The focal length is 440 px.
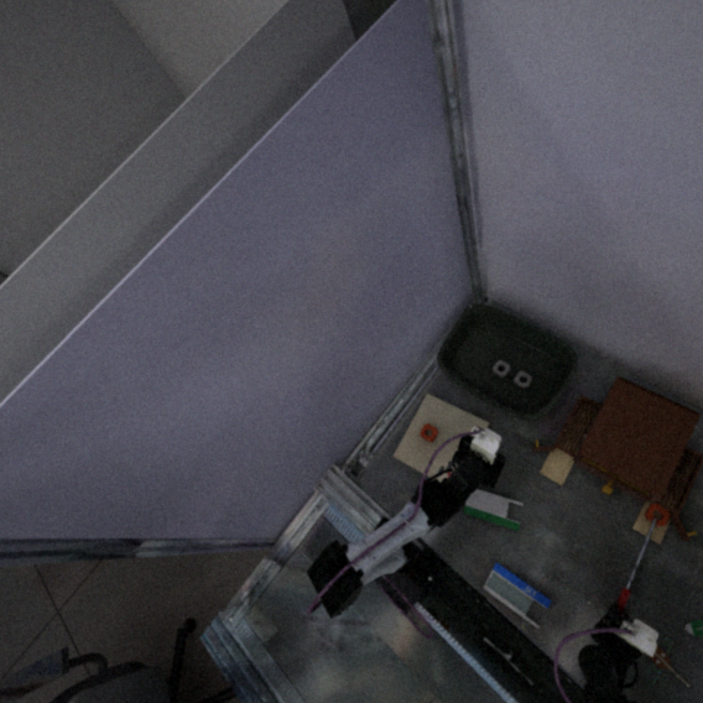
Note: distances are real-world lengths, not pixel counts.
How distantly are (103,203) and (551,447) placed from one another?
1102 mm

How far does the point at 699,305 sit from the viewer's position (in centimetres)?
83.9

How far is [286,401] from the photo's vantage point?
98.2cm

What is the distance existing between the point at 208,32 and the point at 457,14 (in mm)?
859

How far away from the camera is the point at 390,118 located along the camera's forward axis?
0.71 m

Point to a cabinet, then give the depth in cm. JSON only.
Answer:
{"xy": [655, 468], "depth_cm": 97.5}

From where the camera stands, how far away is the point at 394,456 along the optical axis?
4.128 ft

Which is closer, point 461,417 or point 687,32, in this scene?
point 687,32

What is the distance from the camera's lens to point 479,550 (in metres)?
1.14

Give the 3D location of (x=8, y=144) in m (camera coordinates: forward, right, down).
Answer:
(1.512, -1.164, -0.710)

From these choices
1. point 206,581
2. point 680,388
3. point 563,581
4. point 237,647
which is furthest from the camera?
point 206,581

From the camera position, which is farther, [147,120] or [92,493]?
[147,120]

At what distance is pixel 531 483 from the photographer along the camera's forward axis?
1152 millimetres

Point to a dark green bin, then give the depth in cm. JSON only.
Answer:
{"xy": [464, 354], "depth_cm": 133.3}

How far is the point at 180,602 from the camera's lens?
7.112 feet

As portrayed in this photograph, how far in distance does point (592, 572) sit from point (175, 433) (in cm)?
98.6

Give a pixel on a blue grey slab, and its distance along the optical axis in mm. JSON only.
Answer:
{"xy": [520, 603], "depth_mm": 1062}

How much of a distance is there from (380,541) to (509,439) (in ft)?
1.77

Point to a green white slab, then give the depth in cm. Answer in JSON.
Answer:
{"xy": [498, 504], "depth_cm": 115.1}

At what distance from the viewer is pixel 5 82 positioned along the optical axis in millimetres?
1418

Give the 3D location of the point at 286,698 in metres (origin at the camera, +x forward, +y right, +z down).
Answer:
(1.177, -0.159, 0.872)
